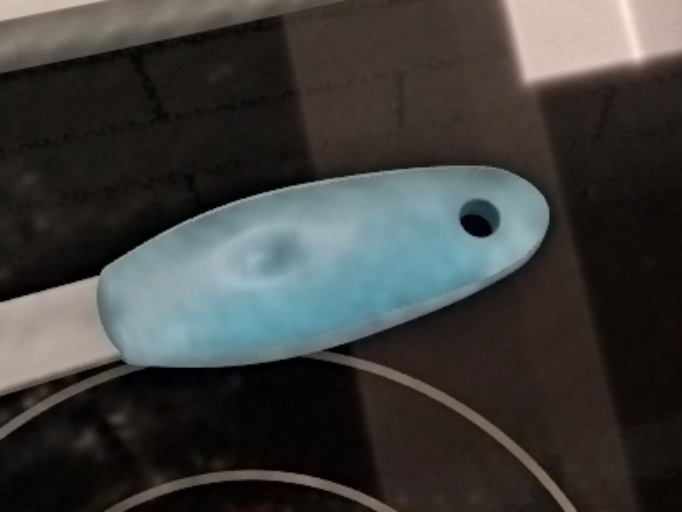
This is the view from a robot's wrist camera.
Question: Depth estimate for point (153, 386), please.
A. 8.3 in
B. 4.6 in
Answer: A.

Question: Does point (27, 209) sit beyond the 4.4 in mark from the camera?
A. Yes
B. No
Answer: A.

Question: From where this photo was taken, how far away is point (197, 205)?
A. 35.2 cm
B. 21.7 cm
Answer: B.

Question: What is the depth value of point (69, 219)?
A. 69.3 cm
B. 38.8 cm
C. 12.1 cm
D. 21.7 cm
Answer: D.

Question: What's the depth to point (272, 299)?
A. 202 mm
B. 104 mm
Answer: A.

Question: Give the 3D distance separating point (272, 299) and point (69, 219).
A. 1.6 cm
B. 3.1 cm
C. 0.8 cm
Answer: B.

